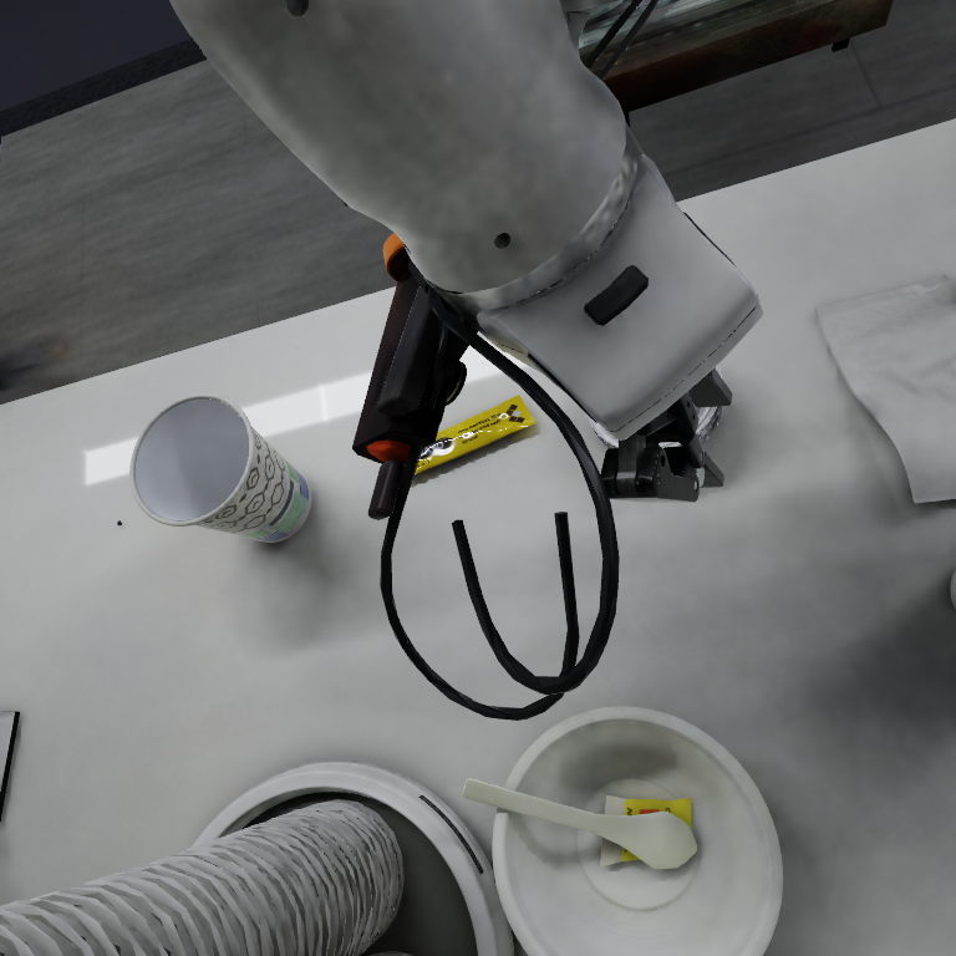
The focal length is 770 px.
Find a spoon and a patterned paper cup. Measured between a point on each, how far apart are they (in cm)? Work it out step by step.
Spoon: at (661, 843), depth ~ 44.7 cm
Patterned paper cup: at (257, 493), depth ~ 50.7 cm
Offset across the image ~ 32.3 cm
Depth offset = 50.7 - 44.7 = 6.0 cm
Total distance = sqrt(offset across the image**2 + depth offset**2) = sqrt(32.3**2 + 6.0**2) = 32.9 cm
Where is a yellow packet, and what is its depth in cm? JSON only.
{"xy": [504, 416], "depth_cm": 56.6}
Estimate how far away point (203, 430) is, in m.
0.542
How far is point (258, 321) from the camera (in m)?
1.740
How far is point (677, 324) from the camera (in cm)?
23.9
